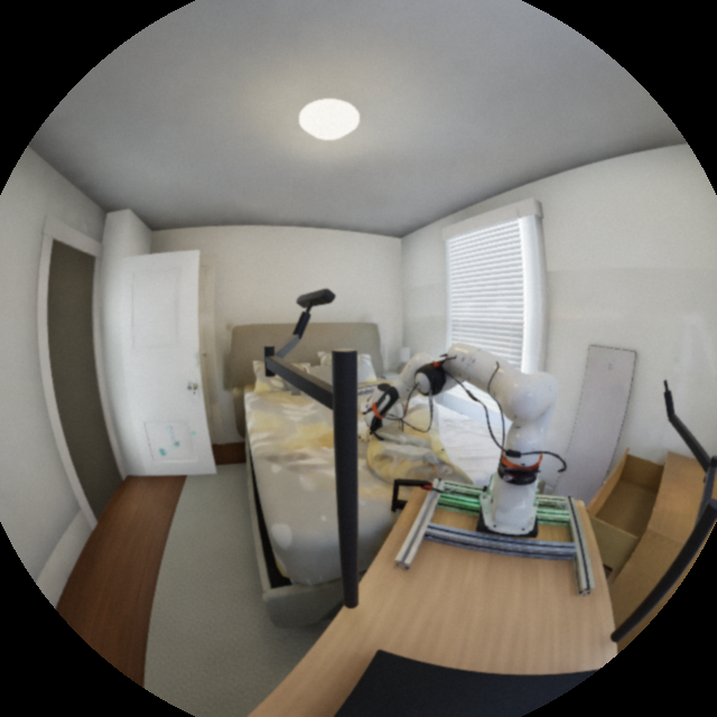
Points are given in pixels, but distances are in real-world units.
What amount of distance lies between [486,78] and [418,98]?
35.5 cm

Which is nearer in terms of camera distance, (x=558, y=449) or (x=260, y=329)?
(x=558, y=449)

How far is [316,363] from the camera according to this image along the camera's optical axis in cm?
291.1

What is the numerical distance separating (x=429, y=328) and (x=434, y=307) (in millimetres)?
252

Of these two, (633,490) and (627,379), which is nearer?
(633,490)

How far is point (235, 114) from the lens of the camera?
2.931 feet

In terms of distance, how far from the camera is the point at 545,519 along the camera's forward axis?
0.569 meters

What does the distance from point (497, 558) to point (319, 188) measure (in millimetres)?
2481

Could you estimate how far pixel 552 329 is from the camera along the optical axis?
1559mm

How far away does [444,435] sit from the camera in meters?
1.518

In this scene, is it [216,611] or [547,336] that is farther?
[547,336]

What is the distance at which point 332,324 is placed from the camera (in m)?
2.926

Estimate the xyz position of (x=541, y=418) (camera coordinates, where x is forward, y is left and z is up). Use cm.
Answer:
(58.8, -48.1, -15.7)

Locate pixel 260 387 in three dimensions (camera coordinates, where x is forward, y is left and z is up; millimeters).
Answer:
(2296, 871, -254)

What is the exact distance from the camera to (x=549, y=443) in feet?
5.210

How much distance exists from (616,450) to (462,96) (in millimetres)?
2155

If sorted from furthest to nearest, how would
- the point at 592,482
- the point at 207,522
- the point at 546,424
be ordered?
the point at 207,522 → the point at 592,482 → the point at 546,424

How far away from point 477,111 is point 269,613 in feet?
7.814

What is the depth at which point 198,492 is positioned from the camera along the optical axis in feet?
5.996

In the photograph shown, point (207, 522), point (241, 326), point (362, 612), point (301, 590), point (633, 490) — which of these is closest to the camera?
point (362, 612)

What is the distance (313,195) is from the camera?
2.046m

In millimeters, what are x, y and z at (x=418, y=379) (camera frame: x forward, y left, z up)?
(828, -186, -64)

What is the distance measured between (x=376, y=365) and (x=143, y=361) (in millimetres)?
2467
